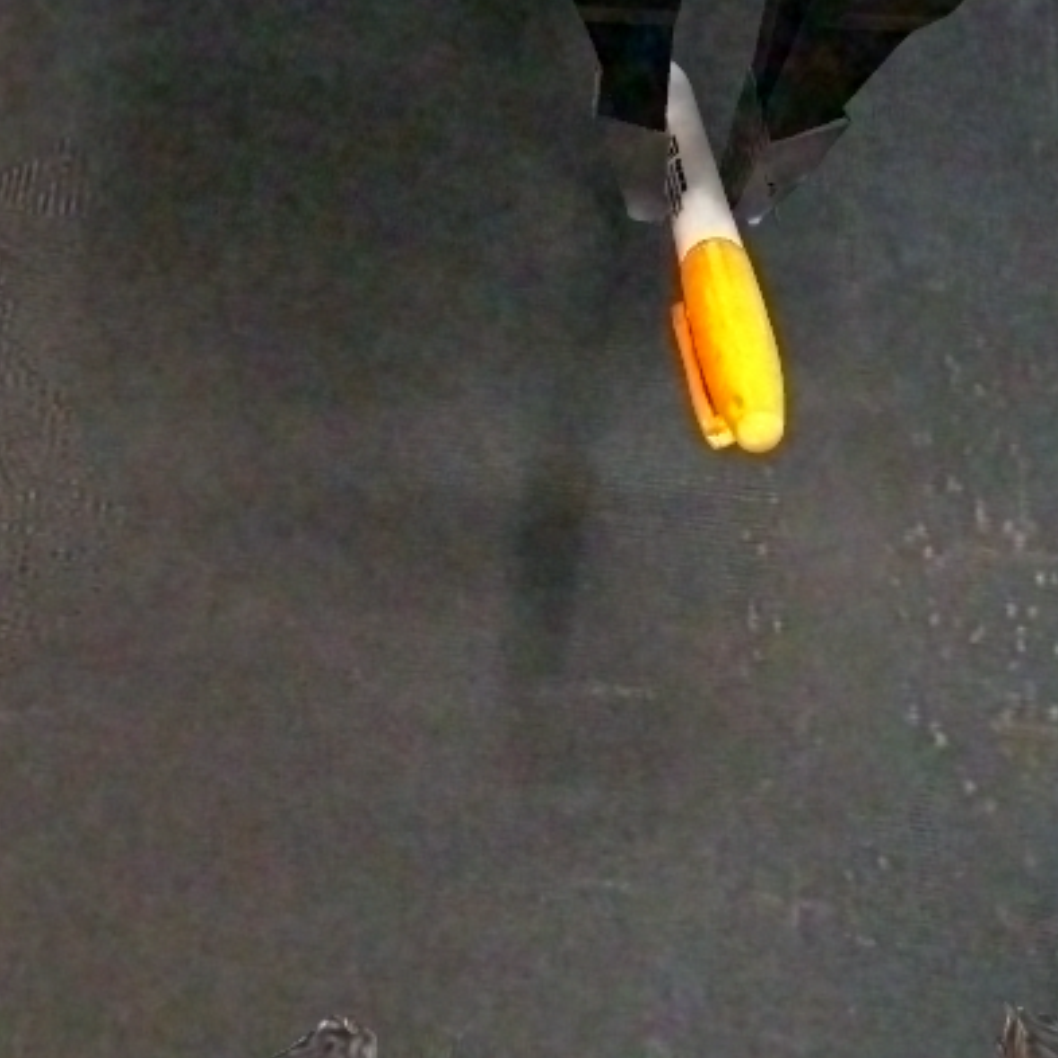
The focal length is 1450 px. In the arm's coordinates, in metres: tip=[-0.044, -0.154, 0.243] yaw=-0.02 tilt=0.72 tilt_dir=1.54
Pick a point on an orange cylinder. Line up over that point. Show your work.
Orange cylinder: pixel (736, 313)
Spot straight below the gripper: (636, 958)
Offset right in the picture ≈ 0.015 m
Offset up in the picture ≈ 0.106 m
Picture right, in the arm's axes = (cos(yaw), sin(yaw)) = (cos(-0.02), sin(-0.02)) = (1.000, -0.020)
Picture up, in the arm's axes = (-sin(yaw), cos(yaw)) = (0.020, 1.000)
Move = offset right × picture right + offset up × picture up = 0.015 × (1.000, -0.020) + 0.106 × (0.020, 1.000) = (0.017, 0.106) m
Target = tip + move = (-0.044, -0.154) + (0.017, 0.106) = (-0.027, -0.048) m
Distance to move = √(0.017² + 0.106²) = 0.107 m
Lined up already (within 0.02 m)? 0.107 ≥ 0.02, so no
